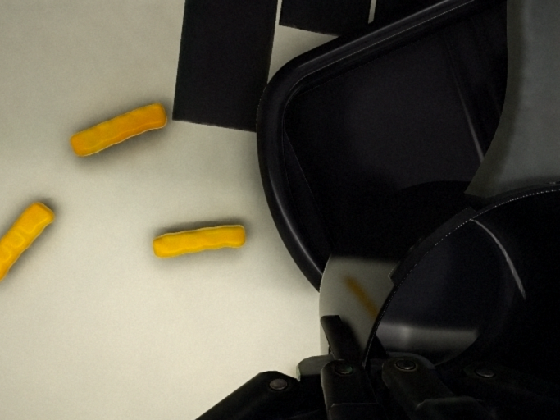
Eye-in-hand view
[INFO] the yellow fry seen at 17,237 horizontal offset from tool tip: left: 15.9 cm
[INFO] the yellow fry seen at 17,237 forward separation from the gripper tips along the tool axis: 9.1 cm
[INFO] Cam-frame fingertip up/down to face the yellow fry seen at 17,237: up
